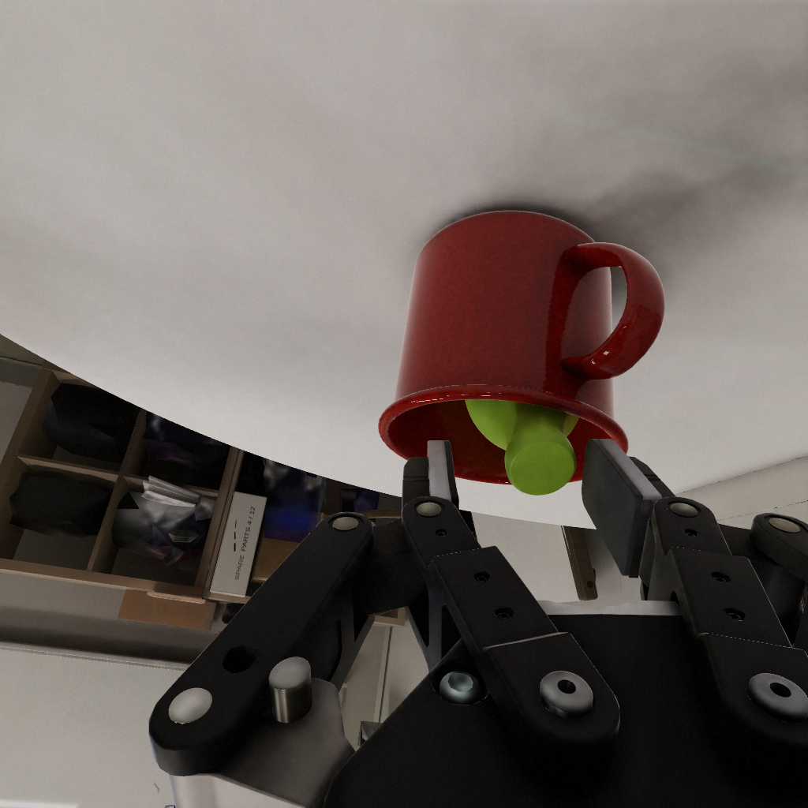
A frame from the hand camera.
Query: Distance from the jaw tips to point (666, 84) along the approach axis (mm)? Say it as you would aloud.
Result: thirty millimetres
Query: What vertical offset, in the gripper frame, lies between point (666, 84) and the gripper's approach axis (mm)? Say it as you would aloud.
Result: up one hundred nine millimetres
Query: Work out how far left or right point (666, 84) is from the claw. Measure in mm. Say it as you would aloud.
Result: right forty-two millimetres
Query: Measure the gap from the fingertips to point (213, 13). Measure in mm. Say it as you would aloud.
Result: one hundred fifty-nine millimetres
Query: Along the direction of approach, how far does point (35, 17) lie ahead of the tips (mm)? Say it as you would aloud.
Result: forty-four millimetres
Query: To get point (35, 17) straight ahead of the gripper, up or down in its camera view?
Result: up
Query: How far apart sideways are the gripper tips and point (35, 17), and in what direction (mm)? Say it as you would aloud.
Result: left one hundred forty-five millimetres
